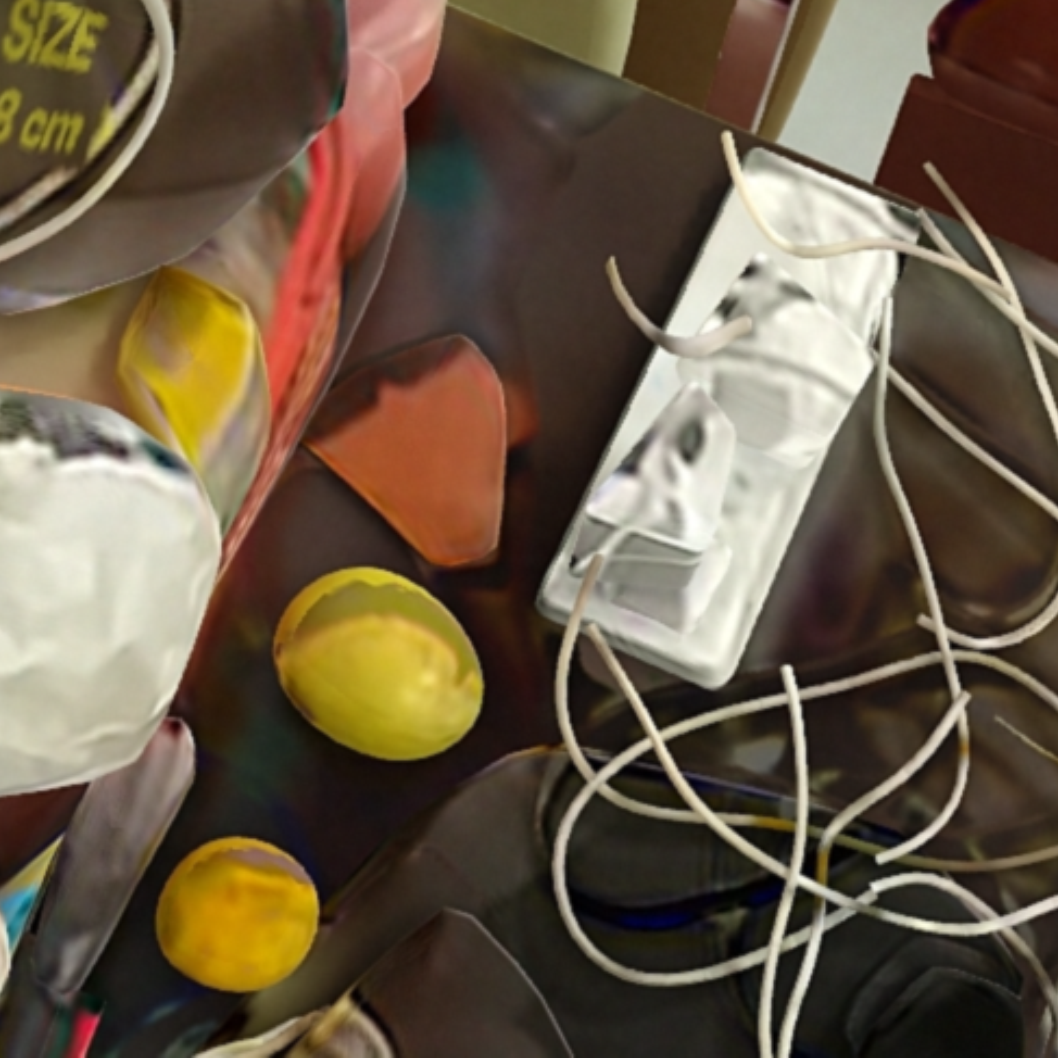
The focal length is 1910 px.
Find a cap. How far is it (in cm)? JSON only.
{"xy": [70, 144], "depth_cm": 65.9}
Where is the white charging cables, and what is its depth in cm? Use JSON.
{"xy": [998, 298], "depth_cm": 81.5}
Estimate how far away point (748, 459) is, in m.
0.771
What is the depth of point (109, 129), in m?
0.663
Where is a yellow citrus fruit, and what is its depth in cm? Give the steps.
Position in the image: (366, 678)
Edge pixels: (304, 590), (455, 742)
Size in the image = sqrt((455 - 304)**2 + (742 - 590)**2) = 214 px
Actual size ~ 8.0 cm
Depth = focal length * actual size / size in the image = 1910 * 8.0 / 214 = 71.4 cm
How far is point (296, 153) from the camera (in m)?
0.705
